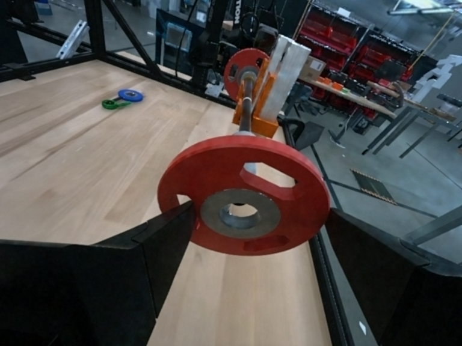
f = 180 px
Query: wrist view, fingers at the rack at <279, 80>, up or down? Reply in plain English.
Result: Needs to go up.
Query: Depth to the rack at <279, 80>, please. Reply in plain English.
Result: Depth: 18.0 centimeters.
Query: Tell me the sideways offset of the rack at <279, 80> relative to the end effector. Reply in plain English.
Result: Looks like 2.0 centimeters right.
